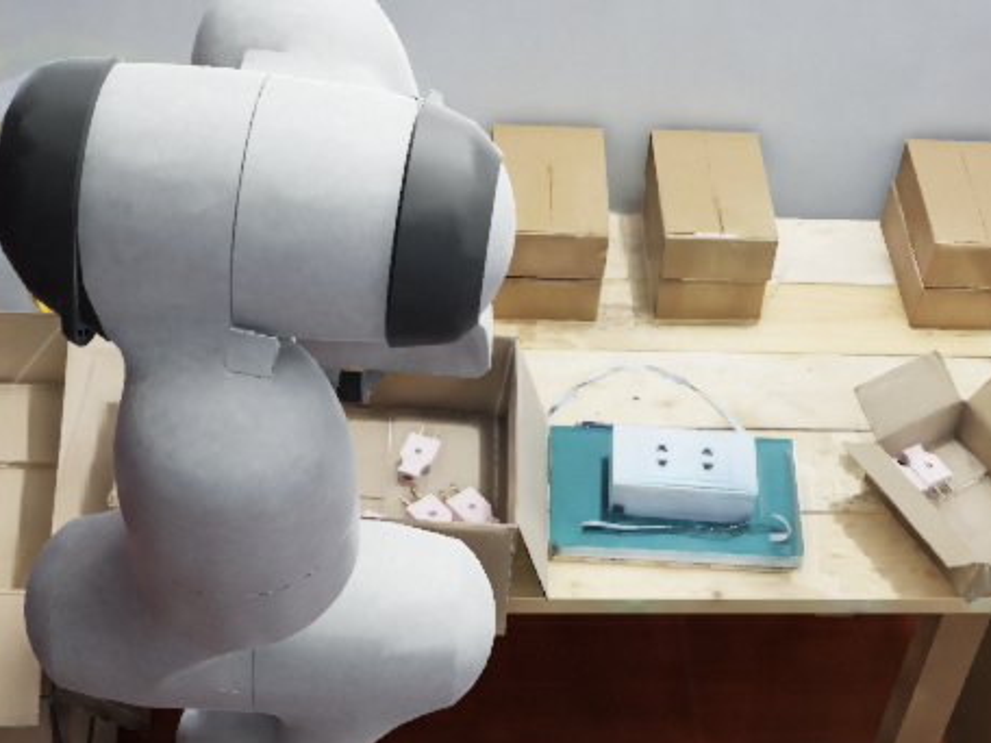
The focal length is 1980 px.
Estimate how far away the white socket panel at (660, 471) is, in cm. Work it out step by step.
Physical size ~ 12.0 cm
Edges: (608, 468), (755, 479)
Size in pixels = sqrt((755 - 608)**2 + (479 - 468)**2) = 147 px
Distance = focal length * physical size / size in pixels = 1980 * 12.0 / 147 = 161.6 cm
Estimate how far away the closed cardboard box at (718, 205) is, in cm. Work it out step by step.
Physical size ~ 11.0 cm
Edges: (649, 205), (770, 205)
Size in pixels = 770 - 649 = 121 px
Distance = focal length * physical size / size in pixels = 1980 * 11.0 / 121 = 180.0 cm
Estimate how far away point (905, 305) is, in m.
1.843
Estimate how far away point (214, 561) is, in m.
0.868
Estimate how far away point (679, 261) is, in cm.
174.6
